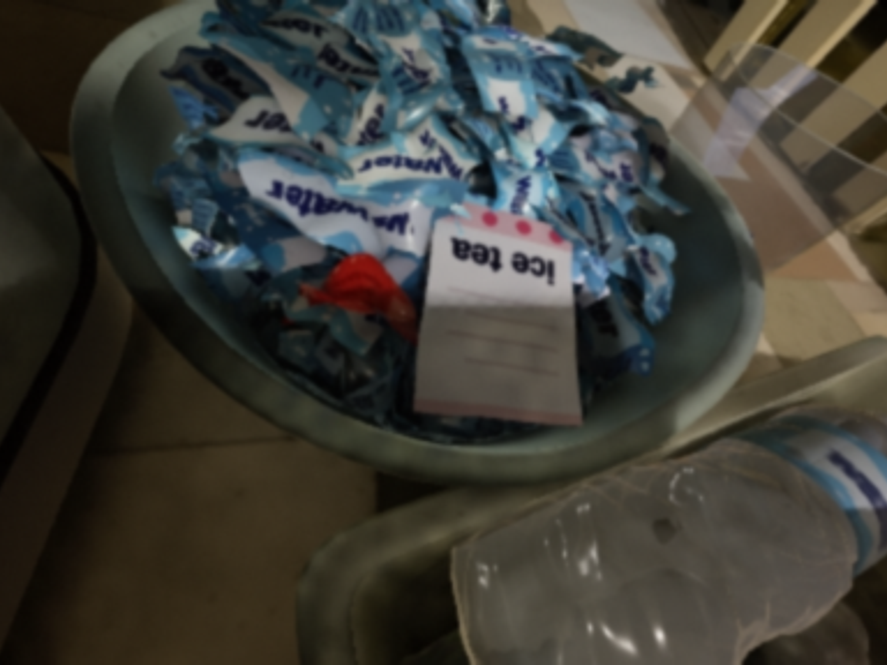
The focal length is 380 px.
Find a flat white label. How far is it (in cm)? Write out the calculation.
Pixel: (497, 299)
Endpoints: (425, 305), (575, 318)
Size in pixels = √((575 - 425)² + (318 - 305)²) = 151 px
Physical size ≈ 7.9 cm
Distance from the camera = focal length × physical size / size in pixels = 380 × 7.9 / 151 = 19.9 cm
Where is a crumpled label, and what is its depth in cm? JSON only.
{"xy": [539, 197], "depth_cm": 23.5}
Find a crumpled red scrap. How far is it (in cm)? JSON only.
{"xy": [345, 287], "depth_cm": 18.4}
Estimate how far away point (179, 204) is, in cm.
21.4
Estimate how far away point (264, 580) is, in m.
0.23
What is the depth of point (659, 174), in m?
0.34
